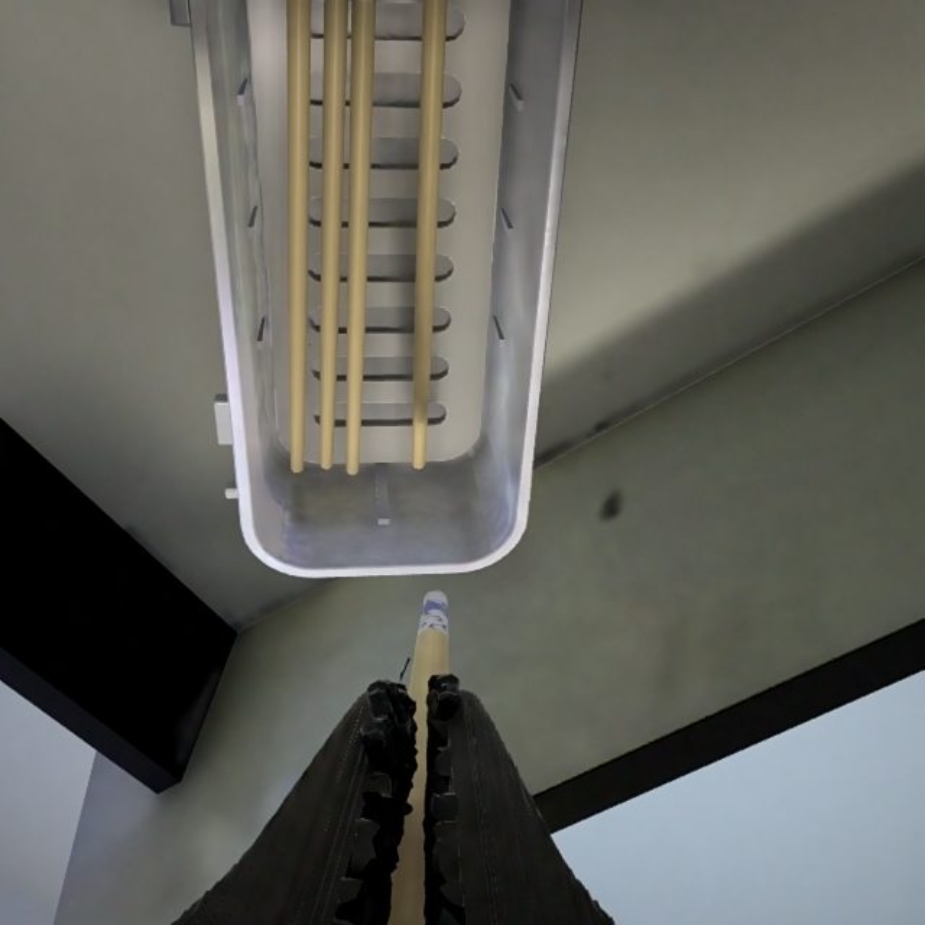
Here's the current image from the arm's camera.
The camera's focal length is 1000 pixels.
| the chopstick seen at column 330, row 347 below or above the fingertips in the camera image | above |
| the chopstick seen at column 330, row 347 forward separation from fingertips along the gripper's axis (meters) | 0.248 |
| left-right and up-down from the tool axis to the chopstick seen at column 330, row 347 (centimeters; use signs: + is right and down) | (-4.3, 6.3) |
